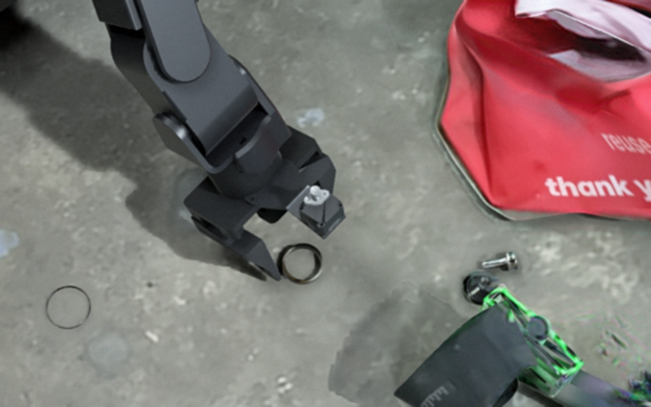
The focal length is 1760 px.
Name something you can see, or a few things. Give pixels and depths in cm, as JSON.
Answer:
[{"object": "metal ring", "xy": [306, 245], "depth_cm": 146.1}, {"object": "bolt", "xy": [512, 255], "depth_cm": 145.3}]

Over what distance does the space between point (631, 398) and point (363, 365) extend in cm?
21.7

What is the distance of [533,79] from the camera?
142.3 centimetres

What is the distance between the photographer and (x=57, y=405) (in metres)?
1.419

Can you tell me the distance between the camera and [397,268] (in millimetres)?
1465

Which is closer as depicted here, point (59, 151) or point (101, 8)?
point (101, 8)

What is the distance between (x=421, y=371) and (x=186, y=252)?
0.254 meters

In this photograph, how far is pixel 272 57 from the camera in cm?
153.1

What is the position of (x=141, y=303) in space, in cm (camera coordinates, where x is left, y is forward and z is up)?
(15.1, 145.0, -8.2)

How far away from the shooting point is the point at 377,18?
1546 millimetres

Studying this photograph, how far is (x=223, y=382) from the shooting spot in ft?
4.685

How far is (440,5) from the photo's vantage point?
5.091 feet

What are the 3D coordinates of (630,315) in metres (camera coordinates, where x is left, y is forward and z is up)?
(-0.252, 1.454, -0.093)

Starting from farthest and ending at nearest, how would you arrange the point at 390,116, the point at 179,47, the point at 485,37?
the point at 390,116 > the point at 485,37 > the point at 179,47

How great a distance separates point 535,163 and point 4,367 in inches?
18.34

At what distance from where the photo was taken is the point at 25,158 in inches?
58.81

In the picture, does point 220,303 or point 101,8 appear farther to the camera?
point 220,303

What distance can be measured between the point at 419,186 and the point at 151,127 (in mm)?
235
